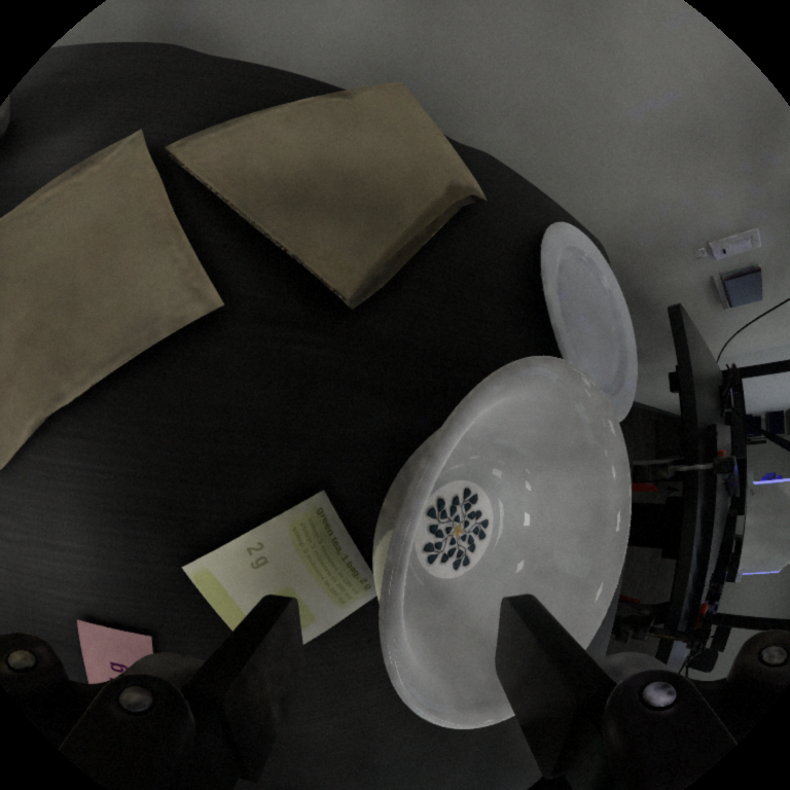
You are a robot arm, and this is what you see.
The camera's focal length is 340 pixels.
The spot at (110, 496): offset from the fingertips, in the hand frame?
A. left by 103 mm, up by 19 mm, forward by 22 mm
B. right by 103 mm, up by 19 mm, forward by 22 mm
A
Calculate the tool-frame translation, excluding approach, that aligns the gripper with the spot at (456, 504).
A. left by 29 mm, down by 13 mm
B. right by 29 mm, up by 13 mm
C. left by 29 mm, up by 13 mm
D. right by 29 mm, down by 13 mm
B
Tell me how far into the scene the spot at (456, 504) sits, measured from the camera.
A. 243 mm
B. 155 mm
B
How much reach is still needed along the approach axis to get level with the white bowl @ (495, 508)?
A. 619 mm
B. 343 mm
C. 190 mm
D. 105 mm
D
